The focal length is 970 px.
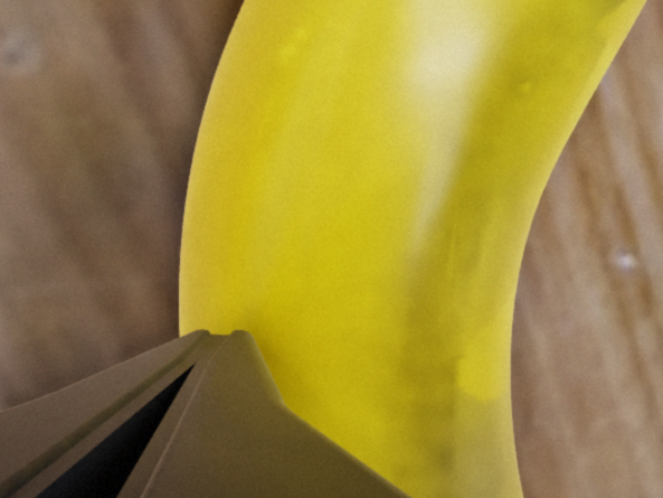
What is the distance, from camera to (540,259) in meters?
0.14

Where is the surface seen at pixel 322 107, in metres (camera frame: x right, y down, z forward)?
(-0.001, -0.013, 0.091)

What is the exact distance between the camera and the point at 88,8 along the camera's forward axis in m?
0.12

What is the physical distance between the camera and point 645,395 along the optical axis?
0.15 m

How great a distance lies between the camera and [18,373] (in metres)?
0.12

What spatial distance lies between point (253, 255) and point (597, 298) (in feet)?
0.23

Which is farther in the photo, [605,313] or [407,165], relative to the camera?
[605,313]

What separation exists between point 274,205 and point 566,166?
60mm

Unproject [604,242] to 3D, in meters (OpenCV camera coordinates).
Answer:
(0.040, -0.001, 0.143)

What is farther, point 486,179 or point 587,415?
point 587,415

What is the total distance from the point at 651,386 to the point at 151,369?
10.6 centimetres

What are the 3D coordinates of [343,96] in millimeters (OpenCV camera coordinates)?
(1, -14, 90)

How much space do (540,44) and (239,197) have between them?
32 mm

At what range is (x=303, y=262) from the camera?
9.4 centimetres

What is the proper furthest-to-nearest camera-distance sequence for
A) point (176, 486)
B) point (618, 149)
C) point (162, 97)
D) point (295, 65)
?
point (618, 149) → point (162, 97) → point (295, 65) → point (176, 486)

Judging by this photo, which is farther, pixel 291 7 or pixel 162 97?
pixel 162 97

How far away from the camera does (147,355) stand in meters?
0.07

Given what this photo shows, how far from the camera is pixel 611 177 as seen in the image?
141 mm

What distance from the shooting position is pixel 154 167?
0.399ft

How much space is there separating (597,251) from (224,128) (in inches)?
2.65

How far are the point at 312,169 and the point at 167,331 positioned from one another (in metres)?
0.04

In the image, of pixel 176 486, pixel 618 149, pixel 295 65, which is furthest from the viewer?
pixel 618 149

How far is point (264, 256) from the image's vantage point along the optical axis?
95 mm
